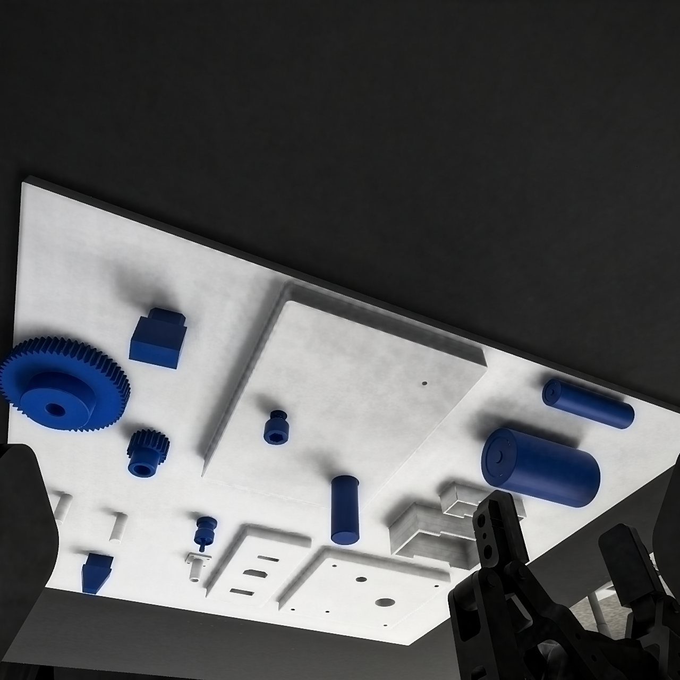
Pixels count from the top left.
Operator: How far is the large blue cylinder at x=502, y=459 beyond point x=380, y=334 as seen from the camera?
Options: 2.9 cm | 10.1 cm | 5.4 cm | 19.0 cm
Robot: 5.4 cm
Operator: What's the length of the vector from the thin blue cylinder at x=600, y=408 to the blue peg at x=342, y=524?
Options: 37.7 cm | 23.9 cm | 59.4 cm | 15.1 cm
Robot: 15.1 cm
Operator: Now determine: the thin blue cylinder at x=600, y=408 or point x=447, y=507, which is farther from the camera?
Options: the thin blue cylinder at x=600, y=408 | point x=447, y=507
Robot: point x=447, y=507
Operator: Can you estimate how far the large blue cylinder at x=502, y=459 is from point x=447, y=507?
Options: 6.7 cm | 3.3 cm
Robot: 6.7 cm
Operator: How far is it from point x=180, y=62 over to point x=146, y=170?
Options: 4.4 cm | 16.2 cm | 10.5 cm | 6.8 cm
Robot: 4.4 cm
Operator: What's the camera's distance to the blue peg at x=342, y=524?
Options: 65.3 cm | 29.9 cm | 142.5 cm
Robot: 29.9 cm
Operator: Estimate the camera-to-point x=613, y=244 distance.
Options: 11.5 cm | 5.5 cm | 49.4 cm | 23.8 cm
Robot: 23.8 cm
